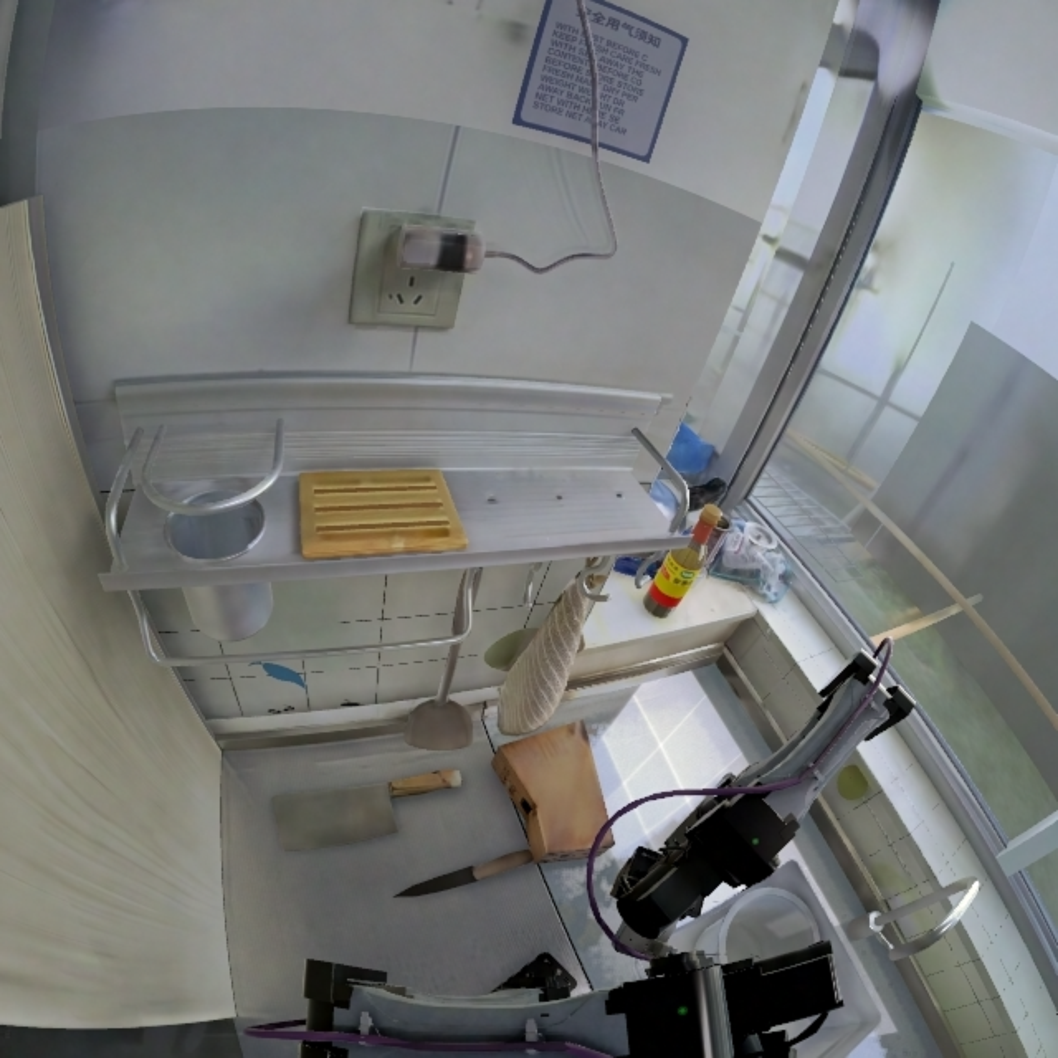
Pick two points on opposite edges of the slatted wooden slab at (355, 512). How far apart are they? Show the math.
Actual size ≈ 12.6 cm
Edges: (299, 515), (454, 508)
Apparent size = sqrt((454 - 299)^2 + (515 - 508)^2) = 155 px
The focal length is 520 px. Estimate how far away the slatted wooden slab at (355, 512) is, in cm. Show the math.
Depth = focal length * actual size / apparent size = 520 * 12.6 / 155 = 42.3 cm
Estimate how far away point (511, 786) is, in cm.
72.7
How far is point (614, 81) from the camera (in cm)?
28.6
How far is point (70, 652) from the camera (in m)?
0.28
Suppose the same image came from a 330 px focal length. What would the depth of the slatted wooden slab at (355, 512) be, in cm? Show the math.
Depth = focal length * actual size / apparent size = 330 * 12.6 / 155 = 26.8 cm
